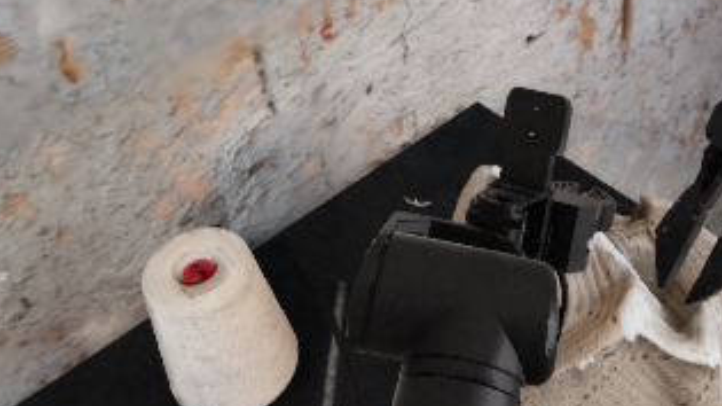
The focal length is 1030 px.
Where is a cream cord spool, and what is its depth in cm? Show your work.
Location: (241, 333)
Endpoints: (158, 343), (279, 302)
Apparent size = sqrt((279 - 158)^2 + (343 - 302)^2) = 128 px
Physical size: about 11.5 cm
Distance = focal length * physical size / apparent size = 1030 * 11.5 / 128 = 92.5 cm
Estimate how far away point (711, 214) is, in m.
2.116
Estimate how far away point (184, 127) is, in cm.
102.6
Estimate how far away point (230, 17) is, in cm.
100.9
